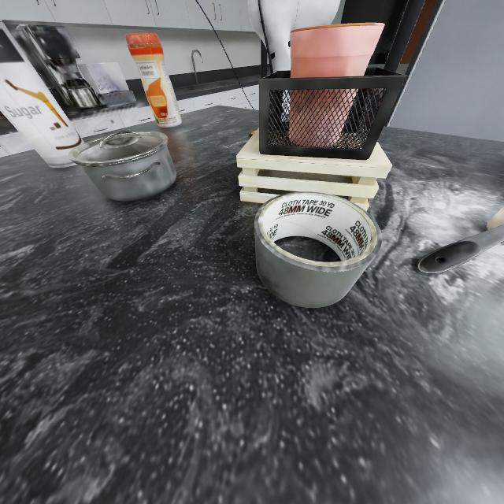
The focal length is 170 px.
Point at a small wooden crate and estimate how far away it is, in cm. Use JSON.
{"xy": [356, 168], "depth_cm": 17.1}
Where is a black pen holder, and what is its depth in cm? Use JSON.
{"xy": [381, 79], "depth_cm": 13.0}
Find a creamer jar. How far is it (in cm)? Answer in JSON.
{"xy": [154, 80], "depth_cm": 42.7}
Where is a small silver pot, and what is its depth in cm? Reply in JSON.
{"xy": [150, 177], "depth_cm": 23.2}
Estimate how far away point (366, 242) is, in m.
0.119
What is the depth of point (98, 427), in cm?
9.5
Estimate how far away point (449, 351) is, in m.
0.112
